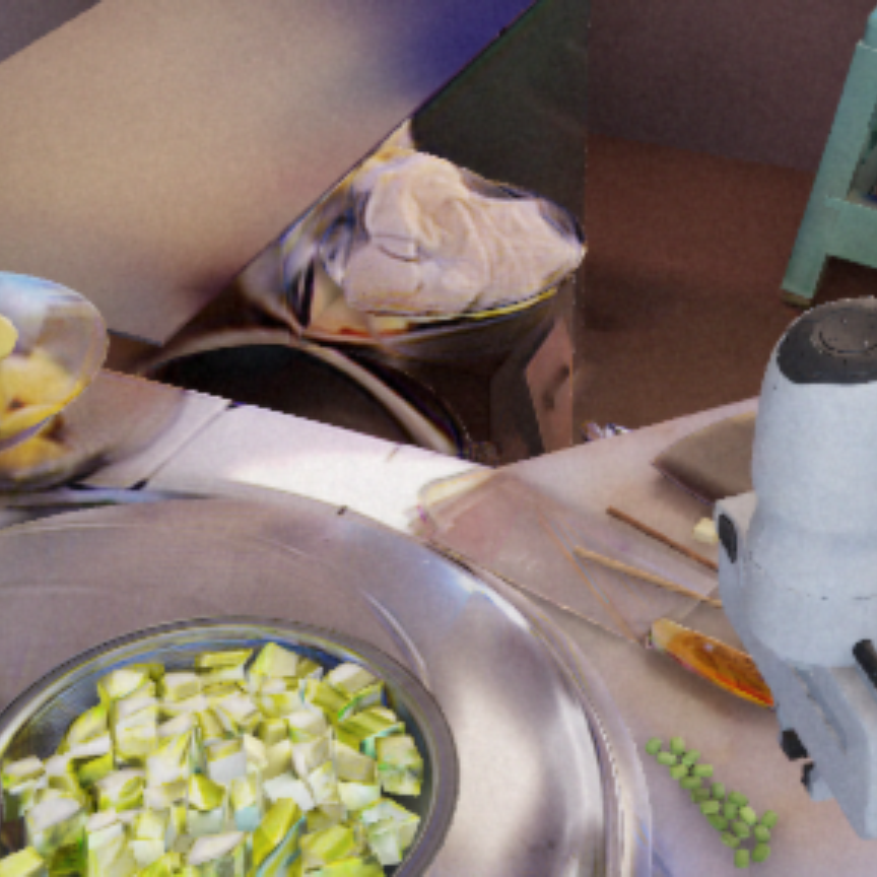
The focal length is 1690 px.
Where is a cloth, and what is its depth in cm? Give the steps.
Pixel: (436, 263)
Edges: (353, 231), (559, 231)
Size in the image = 559 - 353 = 206 px
True size ≈ 20.0 cm
Depth = focal length × true size / size in the image = 1690 × 20.0 / 206 = 164.1 cm
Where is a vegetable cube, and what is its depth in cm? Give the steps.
Pixel: (290, 662)
Edges: (249, 670), (306, 660)
Size in the image = √((306 - 249)² + (670 - 660)²) = 58 px
True size ≈ 3.1 cm
Depth = focal length × true size / size in the image = 1690 × 3.1 / 58 = 90.3 cm
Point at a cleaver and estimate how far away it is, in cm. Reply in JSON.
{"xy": [540, 552], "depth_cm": 118.5}
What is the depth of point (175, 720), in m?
0.855
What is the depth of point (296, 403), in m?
1.632
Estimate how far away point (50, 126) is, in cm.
175.8
